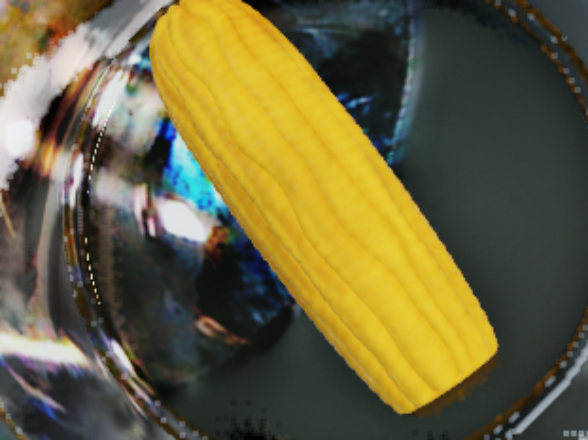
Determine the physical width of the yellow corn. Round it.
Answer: 2in
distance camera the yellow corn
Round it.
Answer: 8in
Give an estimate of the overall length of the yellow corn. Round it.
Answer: 6in
